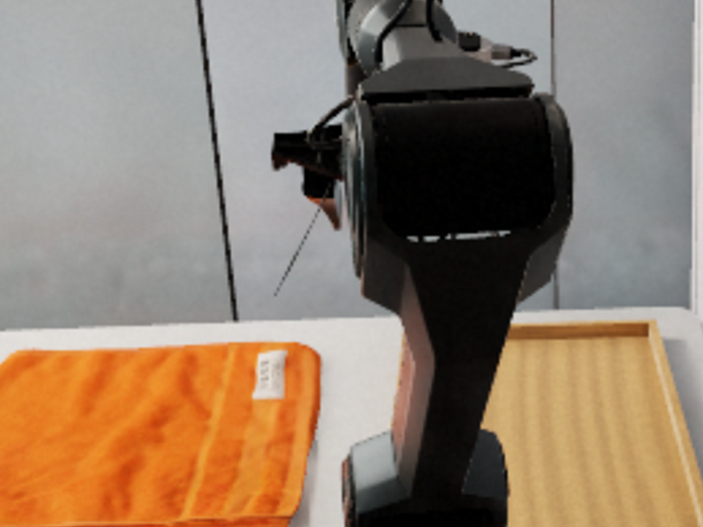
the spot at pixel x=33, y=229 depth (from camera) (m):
1.60
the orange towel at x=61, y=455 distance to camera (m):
1.21
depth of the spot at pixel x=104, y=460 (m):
1.18
